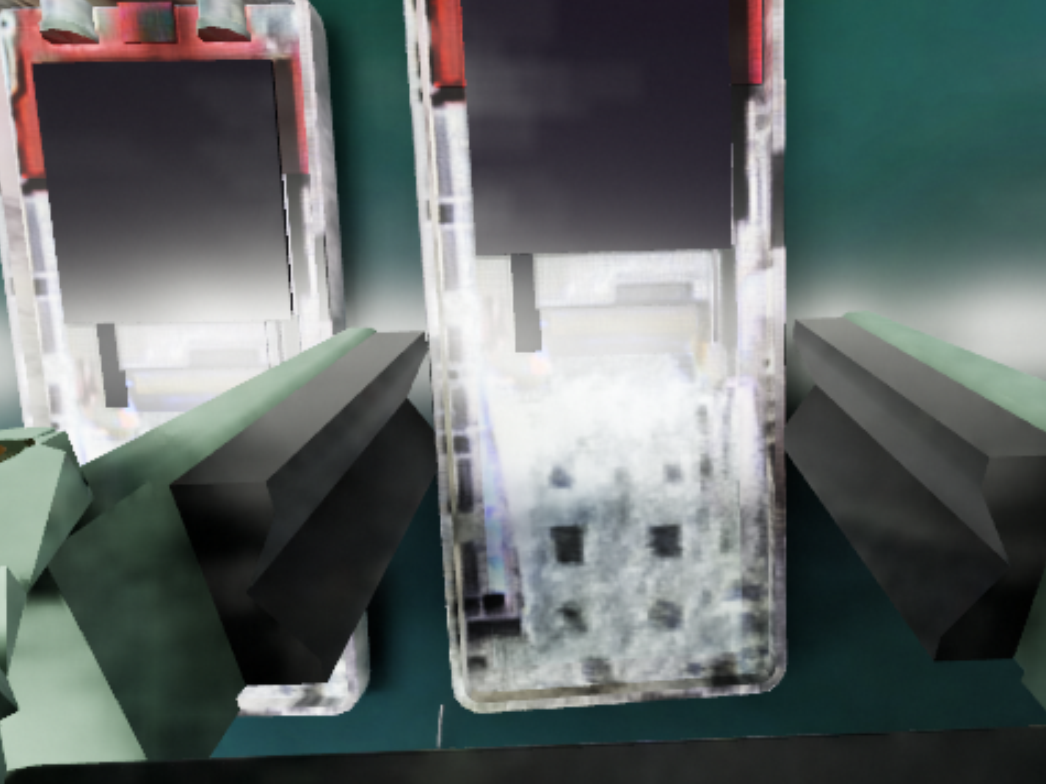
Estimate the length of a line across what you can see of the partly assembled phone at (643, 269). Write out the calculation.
Actual size ≈ 5.8 cm
Opposite edges: (422, 285), (783, 260)
Size in pixels = √((783 - 422)² + (285 - 260)²) = 362 px
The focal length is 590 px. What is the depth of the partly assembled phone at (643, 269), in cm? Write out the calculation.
Distance = focal length × actual size / size in pixels = 590 × 5.8 / 362 = 9.5 cm
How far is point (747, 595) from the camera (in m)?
0.105
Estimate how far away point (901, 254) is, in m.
0.116
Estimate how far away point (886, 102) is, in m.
0.112
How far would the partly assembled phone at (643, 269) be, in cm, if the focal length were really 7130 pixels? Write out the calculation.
Distance = focal length × actual size / size in pixels = 7130 × 5.8 / 362 = 114.2 cm
